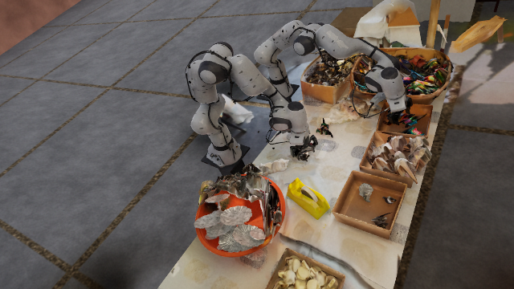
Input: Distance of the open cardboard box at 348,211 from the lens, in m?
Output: 1.30 meters.
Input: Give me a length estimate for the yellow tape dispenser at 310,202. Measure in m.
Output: 0.20 meters.
